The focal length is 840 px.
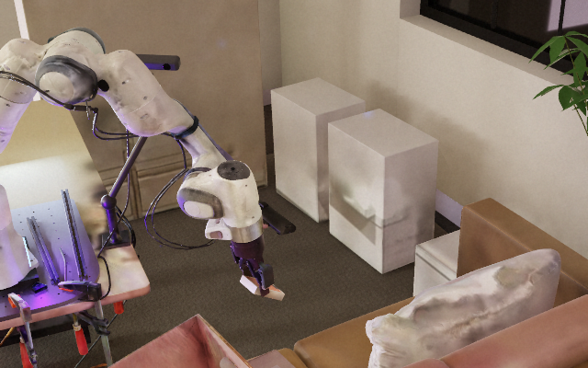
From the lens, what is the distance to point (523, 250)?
223.3cm

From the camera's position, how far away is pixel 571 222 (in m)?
3.034

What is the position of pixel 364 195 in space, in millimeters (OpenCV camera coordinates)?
(275, 45, 3303)

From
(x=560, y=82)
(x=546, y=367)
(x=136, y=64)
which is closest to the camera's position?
(x=546, y=367)

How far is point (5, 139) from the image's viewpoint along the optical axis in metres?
1.856

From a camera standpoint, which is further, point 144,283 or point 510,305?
point 144,283

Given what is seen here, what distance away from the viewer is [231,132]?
381.1 centimetres

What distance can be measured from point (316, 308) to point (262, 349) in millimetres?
300

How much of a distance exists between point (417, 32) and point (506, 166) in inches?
28.33

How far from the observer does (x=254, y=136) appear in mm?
3874

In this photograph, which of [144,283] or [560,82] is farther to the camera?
[560,82]

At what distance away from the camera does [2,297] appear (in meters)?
1.966

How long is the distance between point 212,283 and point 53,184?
3.387 ft

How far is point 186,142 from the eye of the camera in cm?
188.7

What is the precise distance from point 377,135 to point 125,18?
1.111 meters

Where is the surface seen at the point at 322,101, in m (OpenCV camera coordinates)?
(0.119, -0.349, 3.590)

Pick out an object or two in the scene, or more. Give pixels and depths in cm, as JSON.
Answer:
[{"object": "white rectangular block", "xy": [401, 212], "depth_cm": 327.1}]

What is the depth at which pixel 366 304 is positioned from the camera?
10.438 ft
